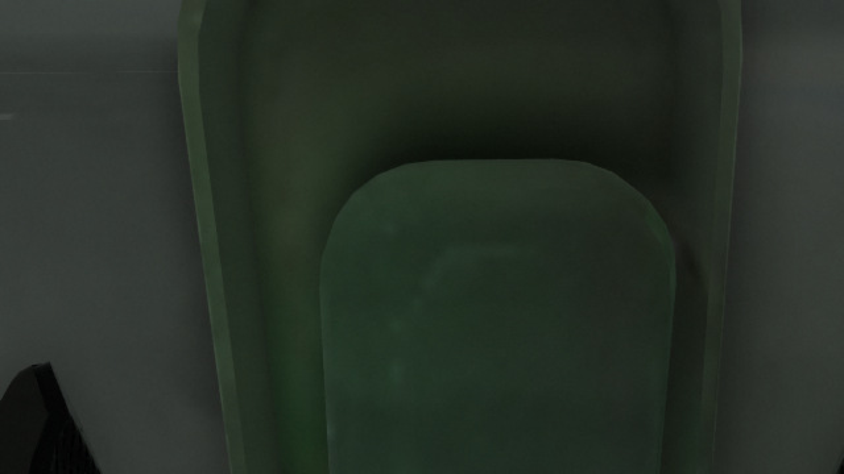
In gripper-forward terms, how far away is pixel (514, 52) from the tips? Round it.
0.02 metres.
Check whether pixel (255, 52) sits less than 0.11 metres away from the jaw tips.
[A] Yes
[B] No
[A] Yes
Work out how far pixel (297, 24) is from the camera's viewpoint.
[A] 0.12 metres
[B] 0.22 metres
[A] 0.12 metres
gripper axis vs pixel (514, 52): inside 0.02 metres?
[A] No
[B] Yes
[A] No
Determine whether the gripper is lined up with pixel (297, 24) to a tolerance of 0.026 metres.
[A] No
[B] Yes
[A] No
